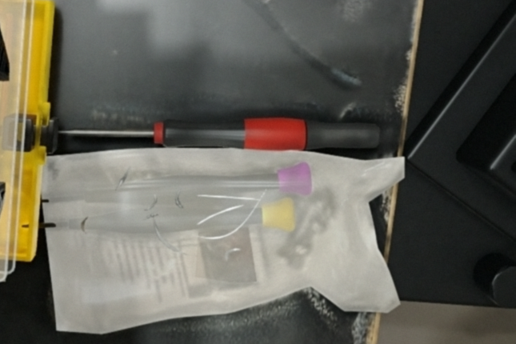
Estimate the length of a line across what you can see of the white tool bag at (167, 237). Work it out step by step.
Physical span ≈ 14.0 cm
Edges: (47, 246), (372, 222)
Span in the image = √((372 - 47)² + (246 - 222)²) = 326 px
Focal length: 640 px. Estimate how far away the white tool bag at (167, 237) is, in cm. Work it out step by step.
Depth = focal length × physical span / span in the image = 640 × 14.0 / 326 = 27.5 cm
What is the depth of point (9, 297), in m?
0.29
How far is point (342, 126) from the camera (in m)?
0.28
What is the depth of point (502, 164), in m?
0.67
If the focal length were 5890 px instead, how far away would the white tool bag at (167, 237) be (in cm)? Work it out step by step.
Depth = focal length × physical span / span in the image = 5890 × 14.0 / 326 = 252.9 cm
